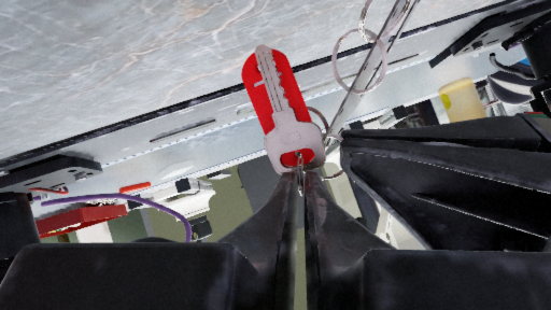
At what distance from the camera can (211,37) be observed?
0.702 feet

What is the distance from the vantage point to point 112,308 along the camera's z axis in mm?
29

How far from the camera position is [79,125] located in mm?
283

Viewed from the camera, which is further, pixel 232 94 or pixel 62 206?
pixel 62 206

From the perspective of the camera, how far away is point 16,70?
179 millimetres

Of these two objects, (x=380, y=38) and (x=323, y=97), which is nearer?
(x=380, y=38)

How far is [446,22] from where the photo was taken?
339 millimetres

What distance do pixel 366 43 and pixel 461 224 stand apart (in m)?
0.217

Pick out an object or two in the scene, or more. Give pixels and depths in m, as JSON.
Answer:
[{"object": "small red bar", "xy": [129, 188], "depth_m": 0.641}, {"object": "flat metal plate", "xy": [380, 44], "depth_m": 0.122}, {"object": "red box", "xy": [98, 214], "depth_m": 0.706}]

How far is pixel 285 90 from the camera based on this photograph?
5.62 inches

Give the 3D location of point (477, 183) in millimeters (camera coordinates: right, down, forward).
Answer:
(81, 11, 144)

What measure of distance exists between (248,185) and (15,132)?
1861mm

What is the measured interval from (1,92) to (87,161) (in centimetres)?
16.6

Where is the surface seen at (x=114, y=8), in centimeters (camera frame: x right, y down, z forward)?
(-7.0, -6.4, 15.8)

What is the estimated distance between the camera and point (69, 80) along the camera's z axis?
20.7cm

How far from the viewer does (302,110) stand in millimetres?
142

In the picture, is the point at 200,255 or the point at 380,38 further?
the point at 380,38

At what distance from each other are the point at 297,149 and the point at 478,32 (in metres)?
0.318
